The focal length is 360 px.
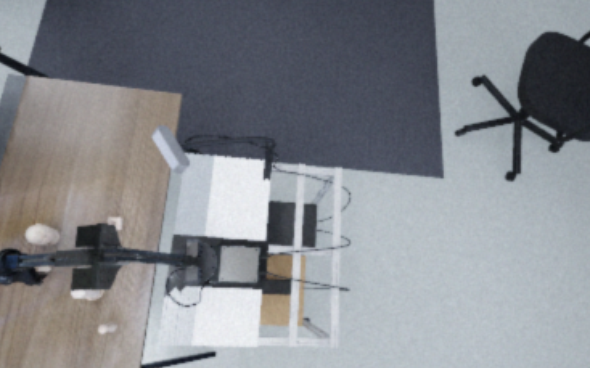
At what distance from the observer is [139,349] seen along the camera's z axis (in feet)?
2.848

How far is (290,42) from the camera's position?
78.47 inches

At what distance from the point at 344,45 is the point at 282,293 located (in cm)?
140.4

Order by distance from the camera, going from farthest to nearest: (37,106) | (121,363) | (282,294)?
1. (282,294)
2. (37,106)
3. (121,363)

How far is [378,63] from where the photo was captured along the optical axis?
202.2cm

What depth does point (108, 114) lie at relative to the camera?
40.21 inches

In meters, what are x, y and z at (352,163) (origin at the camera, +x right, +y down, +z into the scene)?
(0.309, -0.108, 1.835)

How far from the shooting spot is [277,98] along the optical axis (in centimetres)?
188.9

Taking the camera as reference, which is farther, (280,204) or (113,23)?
(113,23)

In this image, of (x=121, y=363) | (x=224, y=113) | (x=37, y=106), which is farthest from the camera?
(x=224, y=113)

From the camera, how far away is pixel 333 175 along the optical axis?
107.8cm

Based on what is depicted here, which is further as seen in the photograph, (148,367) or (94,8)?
(94,8)

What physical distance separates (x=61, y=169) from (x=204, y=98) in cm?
97.3

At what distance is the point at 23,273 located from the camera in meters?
0.780

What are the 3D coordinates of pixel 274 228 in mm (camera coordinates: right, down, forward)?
(-66, 155, 1229)

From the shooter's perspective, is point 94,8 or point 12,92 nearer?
point 12,92

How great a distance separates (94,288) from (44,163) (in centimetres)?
56.2

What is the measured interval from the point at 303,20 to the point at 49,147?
151.7cm

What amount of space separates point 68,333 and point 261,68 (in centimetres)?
148.0

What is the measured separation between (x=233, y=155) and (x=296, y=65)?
0.618 metres

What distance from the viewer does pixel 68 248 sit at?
0.916 m

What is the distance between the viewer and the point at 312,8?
6.801 feet

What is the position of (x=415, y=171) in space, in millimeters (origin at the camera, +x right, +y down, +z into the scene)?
(650, -69, 1862)
